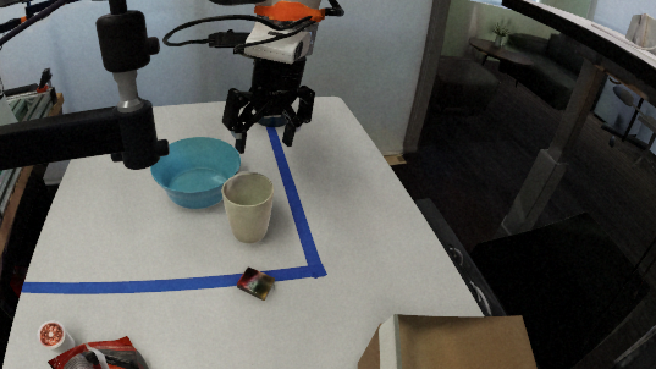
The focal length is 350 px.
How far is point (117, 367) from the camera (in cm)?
34.9
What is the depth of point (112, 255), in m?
0.551
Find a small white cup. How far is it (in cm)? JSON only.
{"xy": [51, 331], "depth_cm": 37.8}
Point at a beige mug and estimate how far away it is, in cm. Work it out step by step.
Pixel: (249, 196)
Edges: (247, 171), (247, 243)
Apparent size = 243 - 171 = 72 px
Actual size ≈ 12.0 cm
Depth = focal length × actual size / apparent size = 350 × 12.0 / 72 = 58.3 cm
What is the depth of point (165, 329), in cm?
45.4
